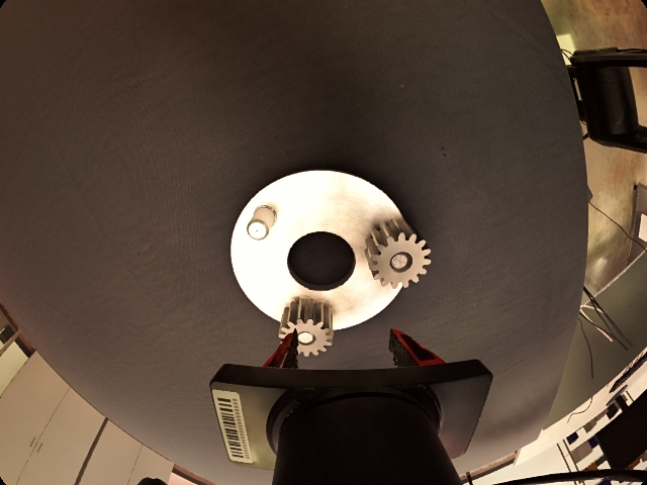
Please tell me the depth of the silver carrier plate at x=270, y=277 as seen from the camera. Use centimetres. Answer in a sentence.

The camera sees the silver carrier plate at x=270, y=277 at a depth of 20.9 cm.

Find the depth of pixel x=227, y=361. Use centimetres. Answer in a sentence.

Pixel x=227, y=361 is at a depth of 26.5 cm.

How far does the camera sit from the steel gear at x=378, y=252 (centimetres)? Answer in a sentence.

The camera depth at the steel gear at x=378, y=252 is 17.4 cm.

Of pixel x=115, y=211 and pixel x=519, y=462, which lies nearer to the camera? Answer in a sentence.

Measured from the camera, the closer of pixel x=115, y=211 and pixel x=519, y=462 is pixel x=115, y=211.

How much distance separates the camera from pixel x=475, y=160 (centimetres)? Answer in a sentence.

Judging by eye, pixel x=475, y=160 is 17.6 cm from the camera.

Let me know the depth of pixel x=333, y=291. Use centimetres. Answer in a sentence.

From the viewpoint of this photo, pixel x=333, y=291 is 21.5 cm away.

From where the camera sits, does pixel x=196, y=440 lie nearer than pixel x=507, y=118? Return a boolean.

false

